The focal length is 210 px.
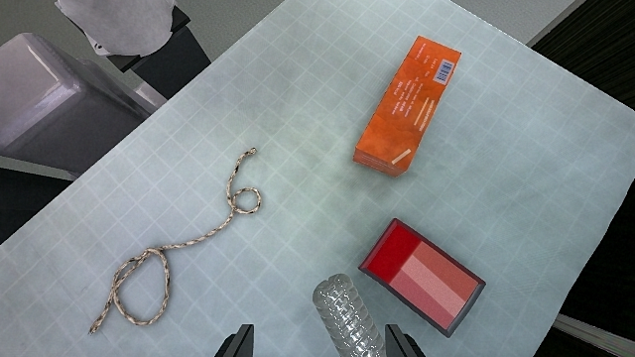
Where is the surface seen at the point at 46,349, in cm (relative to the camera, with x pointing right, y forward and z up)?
(-39.6, 31.2, -25.0)

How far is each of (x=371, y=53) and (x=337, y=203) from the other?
0.302 metres

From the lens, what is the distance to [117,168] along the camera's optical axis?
37.2 centimetres

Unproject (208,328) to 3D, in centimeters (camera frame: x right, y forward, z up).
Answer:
(-16.0, 31.5, -22.1)

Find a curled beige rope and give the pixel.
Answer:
[111,297]

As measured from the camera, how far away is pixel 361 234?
34.2 centimetres

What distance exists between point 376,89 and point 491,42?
25.3cm

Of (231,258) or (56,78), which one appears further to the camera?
(56,78)

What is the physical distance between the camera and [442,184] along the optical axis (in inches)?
14.07

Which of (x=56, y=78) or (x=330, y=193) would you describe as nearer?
(x=330, y=193)

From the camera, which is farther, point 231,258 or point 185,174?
point 185,174

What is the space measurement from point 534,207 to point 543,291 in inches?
4.91

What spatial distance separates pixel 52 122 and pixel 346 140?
573 mm

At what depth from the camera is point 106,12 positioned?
0.349 metres

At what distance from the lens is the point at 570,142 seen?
0.371m

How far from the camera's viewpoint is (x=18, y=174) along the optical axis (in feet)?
1.636

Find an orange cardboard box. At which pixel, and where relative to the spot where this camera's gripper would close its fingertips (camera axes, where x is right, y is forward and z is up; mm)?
(394,146), offset (115, 179, 153)

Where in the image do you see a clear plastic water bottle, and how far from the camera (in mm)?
[356,341], 257 mm

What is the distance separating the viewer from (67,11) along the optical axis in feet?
1.125

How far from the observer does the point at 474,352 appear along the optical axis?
30.4cm
